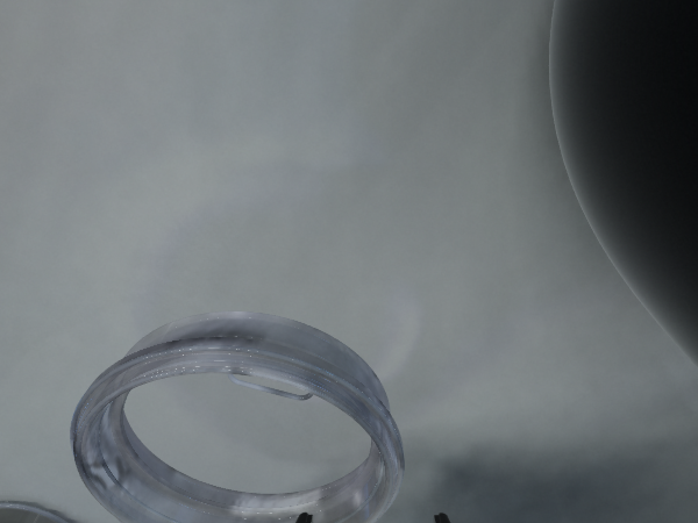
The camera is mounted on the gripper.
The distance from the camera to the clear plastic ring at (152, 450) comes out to 5.0 inches.
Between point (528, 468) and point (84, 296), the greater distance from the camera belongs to point (528, 468).
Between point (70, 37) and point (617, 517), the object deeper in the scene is point (617, 517).
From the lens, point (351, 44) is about 3.4 inches away.
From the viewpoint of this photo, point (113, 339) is 4.9 inches away.
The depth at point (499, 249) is 4.1 inches.
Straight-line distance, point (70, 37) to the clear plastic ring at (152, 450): 3.8 inches.
